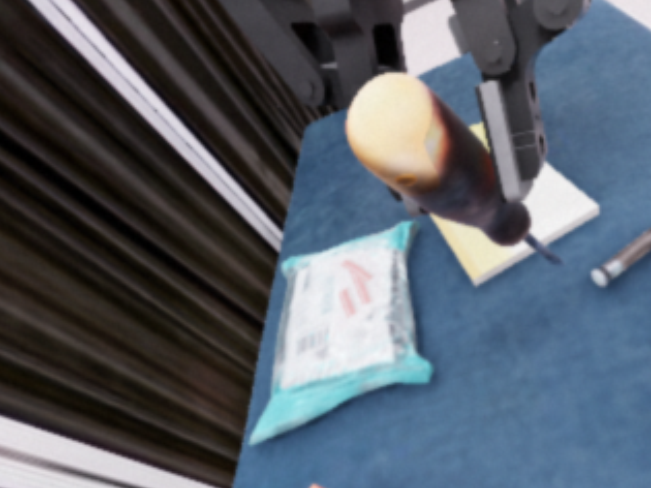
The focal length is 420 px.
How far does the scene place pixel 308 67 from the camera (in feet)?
0.471

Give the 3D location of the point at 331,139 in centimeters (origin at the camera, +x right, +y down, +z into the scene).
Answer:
(3.5, -18.8, 80.2)

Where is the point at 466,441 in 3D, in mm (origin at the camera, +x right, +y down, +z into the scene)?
(114, 154, 307)

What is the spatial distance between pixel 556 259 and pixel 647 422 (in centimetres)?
14.2

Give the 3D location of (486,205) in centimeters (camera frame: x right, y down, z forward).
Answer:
(5.4, -1.2, 12.8)

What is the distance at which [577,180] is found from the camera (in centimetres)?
41.0

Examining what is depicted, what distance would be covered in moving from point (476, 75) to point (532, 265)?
44.4 centimetres

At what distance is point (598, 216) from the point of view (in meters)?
0.365

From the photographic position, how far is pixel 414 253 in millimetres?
481

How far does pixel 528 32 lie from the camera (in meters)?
0.103

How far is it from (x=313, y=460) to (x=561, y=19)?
38.1 centimetres

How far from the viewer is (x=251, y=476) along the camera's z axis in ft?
1.340

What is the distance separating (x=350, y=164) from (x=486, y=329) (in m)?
0.412

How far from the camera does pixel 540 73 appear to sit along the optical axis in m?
0.589

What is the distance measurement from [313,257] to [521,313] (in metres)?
0.267

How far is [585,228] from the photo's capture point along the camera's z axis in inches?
14.35

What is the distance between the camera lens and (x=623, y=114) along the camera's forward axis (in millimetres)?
435

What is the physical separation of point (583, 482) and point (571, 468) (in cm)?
1.2
